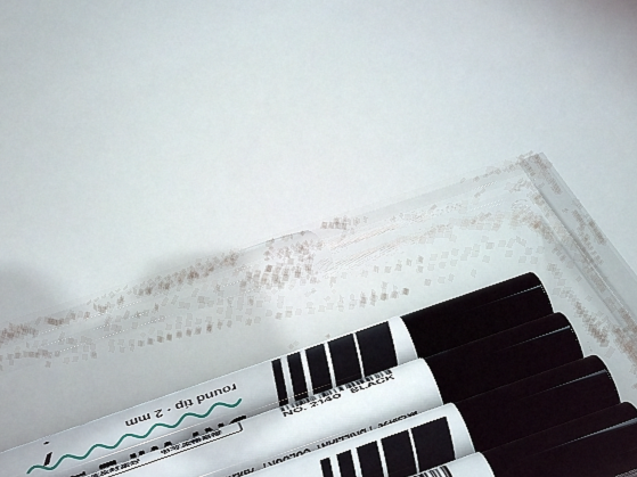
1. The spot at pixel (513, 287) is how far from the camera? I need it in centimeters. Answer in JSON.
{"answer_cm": 35.2}
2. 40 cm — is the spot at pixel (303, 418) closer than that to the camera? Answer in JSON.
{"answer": true}
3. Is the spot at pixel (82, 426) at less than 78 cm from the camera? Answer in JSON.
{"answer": true}
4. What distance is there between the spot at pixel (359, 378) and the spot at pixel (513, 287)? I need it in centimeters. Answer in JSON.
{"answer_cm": 3.9}
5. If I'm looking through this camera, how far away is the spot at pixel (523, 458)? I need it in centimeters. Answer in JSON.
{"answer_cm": 31.1}
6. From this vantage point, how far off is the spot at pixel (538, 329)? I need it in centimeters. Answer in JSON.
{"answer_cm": 34.0}
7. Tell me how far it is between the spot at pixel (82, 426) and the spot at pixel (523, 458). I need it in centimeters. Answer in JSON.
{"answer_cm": 9.4}
